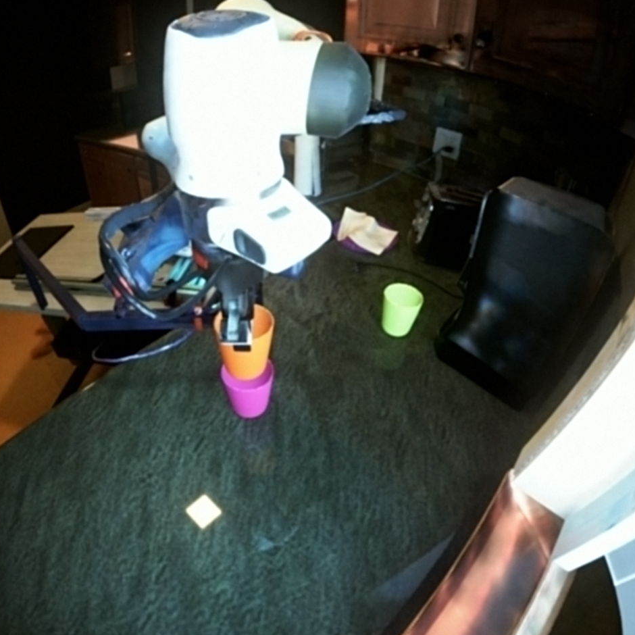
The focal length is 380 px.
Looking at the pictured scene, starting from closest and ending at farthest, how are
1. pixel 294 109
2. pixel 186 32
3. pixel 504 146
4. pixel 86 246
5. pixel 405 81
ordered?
pixel 186 32 < pixel 294 109 < pixel 86 246 < pixel 504 146 < pixel 405 81

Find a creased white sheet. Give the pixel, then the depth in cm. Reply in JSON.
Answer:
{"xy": [363, 233], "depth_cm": 100.9}

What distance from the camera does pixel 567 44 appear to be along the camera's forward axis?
24.86 inches

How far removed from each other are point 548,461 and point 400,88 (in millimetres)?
1526

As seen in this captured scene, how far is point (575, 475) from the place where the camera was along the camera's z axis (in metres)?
0.355

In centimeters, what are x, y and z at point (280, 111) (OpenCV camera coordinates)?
(-2.4, -14.8, 24.2)

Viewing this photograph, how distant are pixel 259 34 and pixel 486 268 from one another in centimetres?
48.4

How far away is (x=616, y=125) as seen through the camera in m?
0.662

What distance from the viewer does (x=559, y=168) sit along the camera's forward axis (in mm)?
1016

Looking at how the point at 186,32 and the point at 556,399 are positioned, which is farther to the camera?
the point at 556,399

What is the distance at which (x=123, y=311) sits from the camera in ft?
0.817

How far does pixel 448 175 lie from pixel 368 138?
0.416m

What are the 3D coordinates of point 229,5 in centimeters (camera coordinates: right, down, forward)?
(-10.8, -42.9, 38.1)

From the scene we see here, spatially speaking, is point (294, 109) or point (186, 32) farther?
point (294, 109)

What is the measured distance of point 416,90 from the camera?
4.413ft

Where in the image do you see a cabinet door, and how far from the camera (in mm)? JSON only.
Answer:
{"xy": [585, 47], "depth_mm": 605}

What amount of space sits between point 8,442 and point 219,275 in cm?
55.4

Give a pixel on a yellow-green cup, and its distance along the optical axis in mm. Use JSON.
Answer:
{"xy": [394, 307], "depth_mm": 688}

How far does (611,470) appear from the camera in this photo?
1.037 ft

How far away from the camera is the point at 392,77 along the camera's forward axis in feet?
4.514
